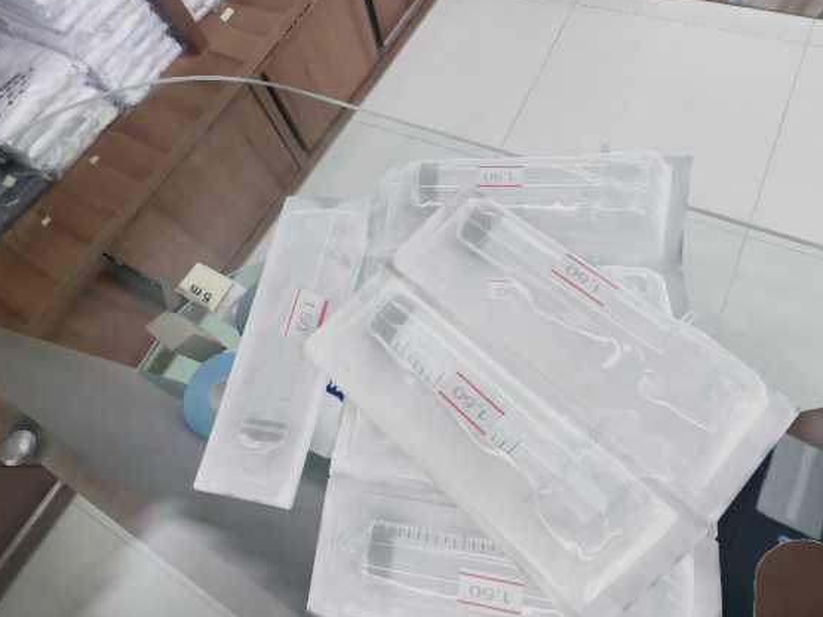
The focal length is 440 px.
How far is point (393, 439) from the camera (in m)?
0.163
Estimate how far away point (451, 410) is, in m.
0.142
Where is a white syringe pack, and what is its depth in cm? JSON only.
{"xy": [258, 396], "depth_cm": 17.8}
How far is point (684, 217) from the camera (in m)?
0.198
